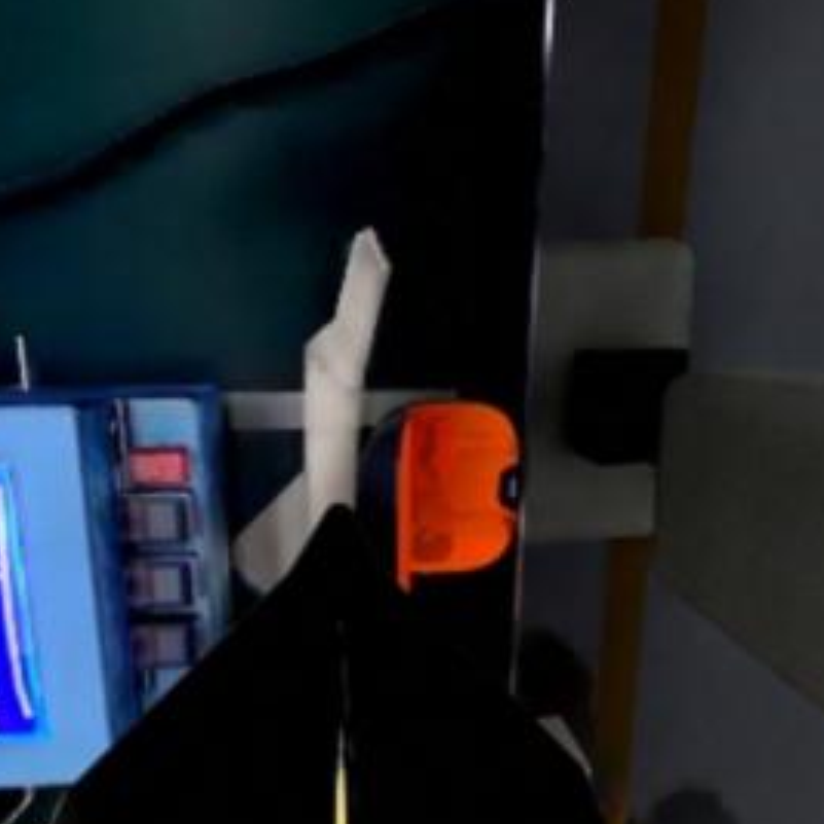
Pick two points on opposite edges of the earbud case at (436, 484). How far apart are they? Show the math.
Actual span ≈ 5.7 cm
Edge pixels: (436, 401), (436, 574)
Span in the image = 574 - 401 = 173 px
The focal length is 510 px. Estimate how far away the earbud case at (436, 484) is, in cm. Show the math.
Depth = focal length × actual span / span in the image = 510 × 5.7 / 173 = 16.8 cm
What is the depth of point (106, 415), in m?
0.14
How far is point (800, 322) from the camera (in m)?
0.97
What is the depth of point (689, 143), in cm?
89.4
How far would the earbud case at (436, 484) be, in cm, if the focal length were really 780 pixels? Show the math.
Depth = focal length × actual span / span in the image = 780 × 5.7 / 173 = 25.7 cm
